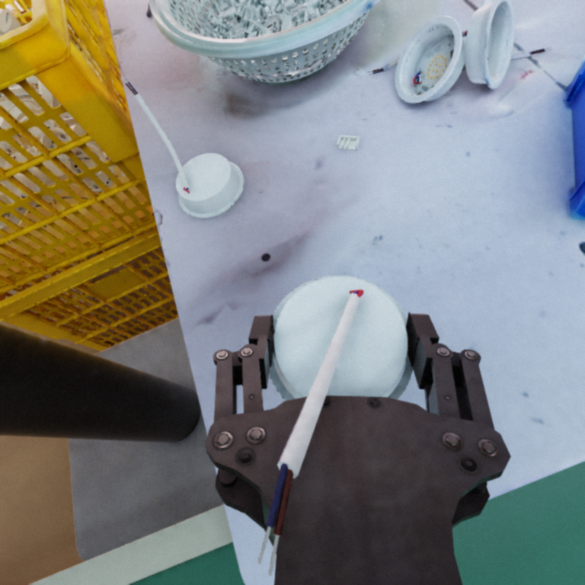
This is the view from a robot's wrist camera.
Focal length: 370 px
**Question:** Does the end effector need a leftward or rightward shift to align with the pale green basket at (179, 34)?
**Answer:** left

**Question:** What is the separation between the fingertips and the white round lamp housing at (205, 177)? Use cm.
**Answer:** 25.9

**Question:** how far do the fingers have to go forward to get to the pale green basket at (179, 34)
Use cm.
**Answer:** 28.3

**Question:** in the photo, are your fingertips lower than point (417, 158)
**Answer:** yes

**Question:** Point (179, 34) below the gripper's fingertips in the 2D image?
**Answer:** no

